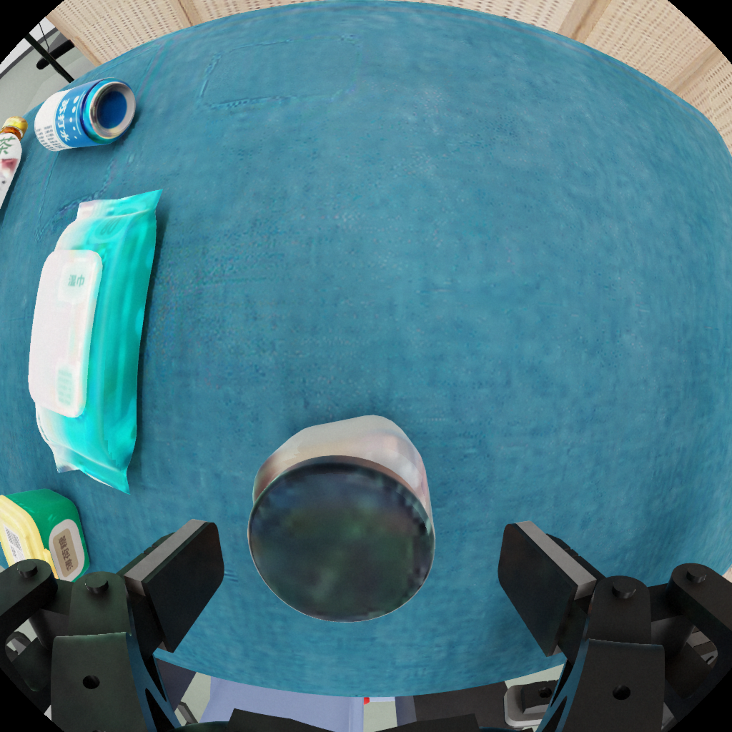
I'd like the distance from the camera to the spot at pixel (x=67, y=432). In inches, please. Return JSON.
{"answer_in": 5.8}

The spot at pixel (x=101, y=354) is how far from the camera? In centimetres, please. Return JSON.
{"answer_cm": 15.0}

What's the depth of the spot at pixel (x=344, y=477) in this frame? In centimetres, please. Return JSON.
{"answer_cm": 9.5}

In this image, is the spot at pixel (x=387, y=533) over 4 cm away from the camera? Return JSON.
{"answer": true}

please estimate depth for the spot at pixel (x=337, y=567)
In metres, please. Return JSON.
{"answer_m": 0.096}

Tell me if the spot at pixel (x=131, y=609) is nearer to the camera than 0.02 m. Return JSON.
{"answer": false}

